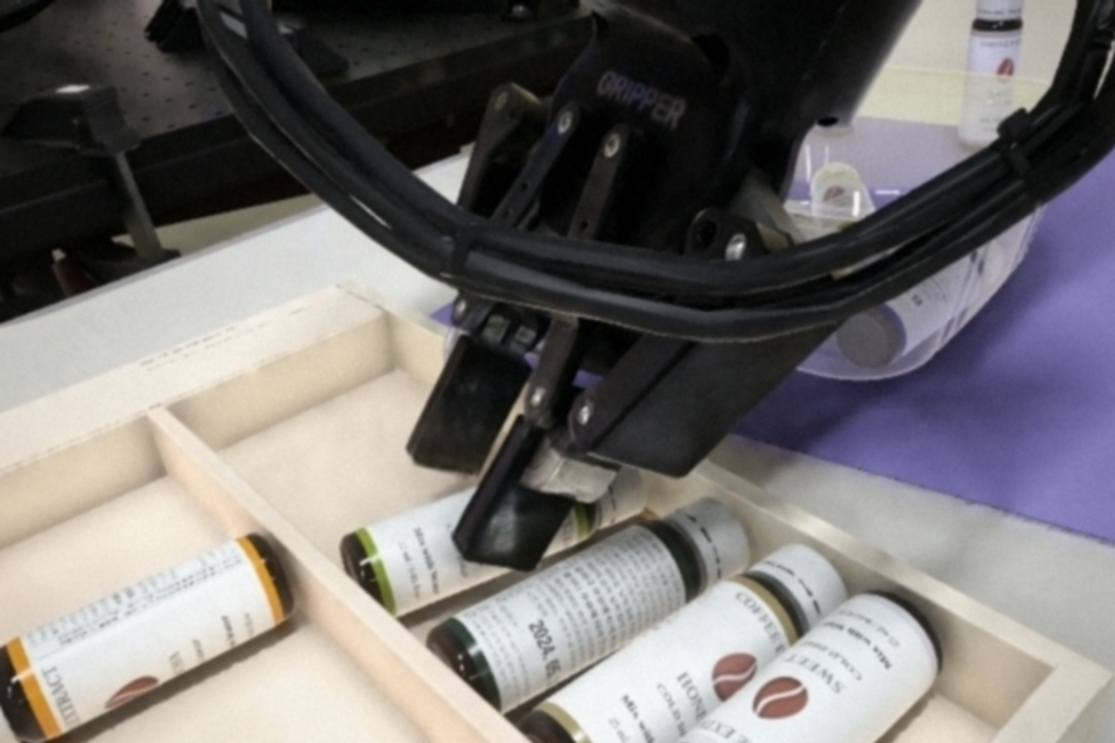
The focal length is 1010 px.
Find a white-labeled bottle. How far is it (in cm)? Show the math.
Location: (228, 609)
Endpoints: (119, 591), (164, 681)
Apparent size = √((164 − 119)² + (681 − 591)²) = 101 px
True size ≈ 2.3 cm
Depth = focal length × true size / apparent size = 1010 × 2.3 / 101 = 23.0 cm
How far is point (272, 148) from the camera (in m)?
0.186
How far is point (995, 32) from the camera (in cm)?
47.9
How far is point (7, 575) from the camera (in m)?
0.284
